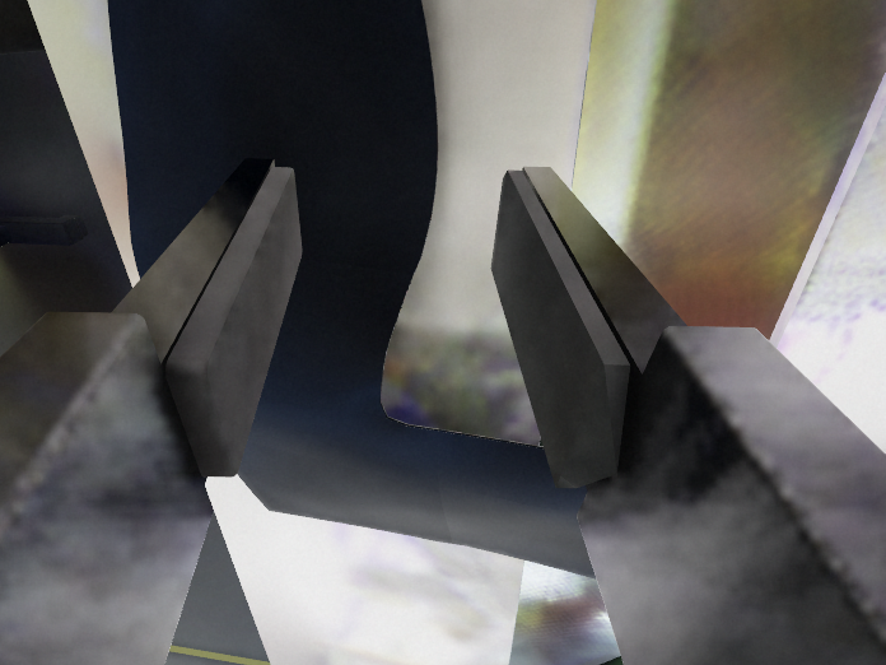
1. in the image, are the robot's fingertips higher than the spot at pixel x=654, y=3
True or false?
false
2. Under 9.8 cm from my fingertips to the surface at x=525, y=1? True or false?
true
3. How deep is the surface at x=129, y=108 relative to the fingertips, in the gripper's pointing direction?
3.0 cm
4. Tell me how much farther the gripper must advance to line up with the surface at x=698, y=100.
3.7 cm
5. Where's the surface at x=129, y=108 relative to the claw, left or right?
left
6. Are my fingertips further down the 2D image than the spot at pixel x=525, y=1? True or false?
true
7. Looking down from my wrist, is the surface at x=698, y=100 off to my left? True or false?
false
